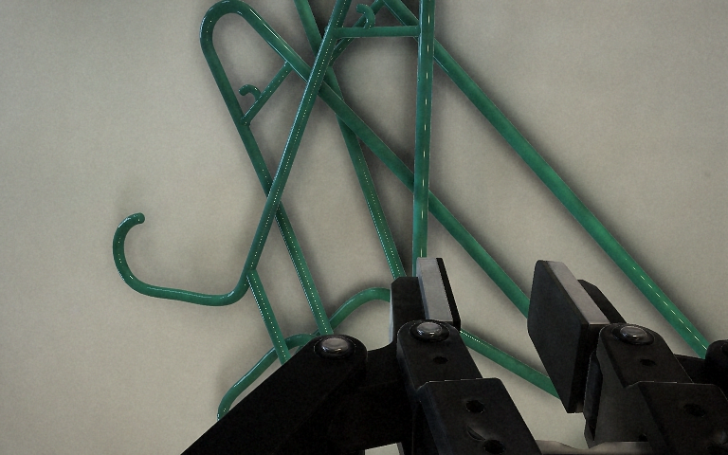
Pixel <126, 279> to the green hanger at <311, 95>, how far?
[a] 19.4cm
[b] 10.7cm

a

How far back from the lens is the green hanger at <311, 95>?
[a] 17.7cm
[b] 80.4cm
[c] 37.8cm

c

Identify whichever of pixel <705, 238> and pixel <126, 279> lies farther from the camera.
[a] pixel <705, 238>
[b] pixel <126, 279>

b

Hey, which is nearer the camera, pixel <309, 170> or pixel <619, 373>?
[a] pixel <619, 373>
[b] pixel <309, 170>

a

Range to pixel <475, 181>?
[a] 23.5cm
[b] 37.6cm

b

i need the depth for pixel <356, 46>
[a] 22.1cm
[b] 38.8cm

b

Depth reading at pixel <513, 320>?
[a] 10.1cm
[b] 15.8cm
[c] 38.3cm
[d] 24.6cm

c

